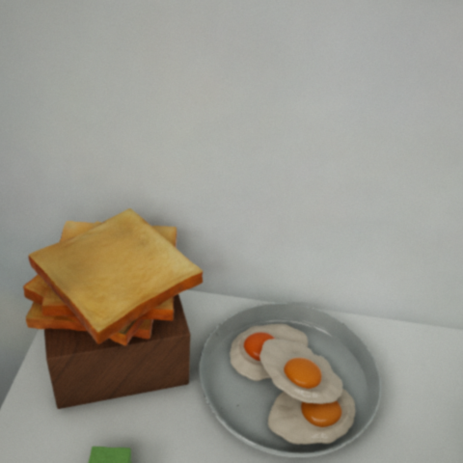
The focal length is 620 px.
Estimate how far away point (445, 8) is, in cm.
48.3
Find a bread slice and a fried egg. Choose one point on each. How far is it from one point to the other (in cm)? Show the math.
Bread slice: pixel (94, 284), depth ≈ 55.1 cm
Fried egg: pixel (315, 421), depth ≈ 59.0 cm
Difference in the image plane ≈ 24.2 cm
Depth difference = 59.0 − 55.1 = 3.9 cm
Straight-line distance = √(difference in the image plane² + depth difference²) = √(24.2² + 3.9²) = 24.5 cm
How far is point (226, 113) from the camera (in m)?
0.574
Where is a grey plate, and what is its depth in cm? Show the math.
Position in the image: (245, 399)
Edge pixels: (201, 350), (377, 409)
Apparent size = √((377 − 201)² + (409 − 350)²) = 186 px
True size ≈ 18.2 cm
Distance from the camera = focal length × true size / apparent size = 620 × 18.2 / 186 = 60.7 cm
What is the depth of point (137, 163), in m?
0.627
